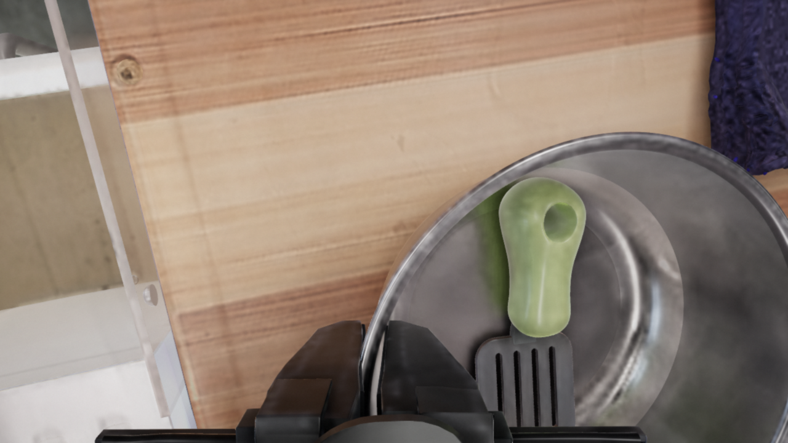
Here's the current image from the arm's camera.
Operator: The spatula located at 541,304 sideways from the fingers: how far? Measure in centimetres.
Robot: 4.6 cm right, roughly.
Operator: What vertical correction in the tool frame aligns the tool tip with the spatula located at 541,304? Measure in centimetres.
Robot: Move 1.2 cm up.
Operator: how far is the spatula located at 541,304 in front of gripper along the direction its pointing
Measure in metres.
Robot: Around 0.014 m to go.
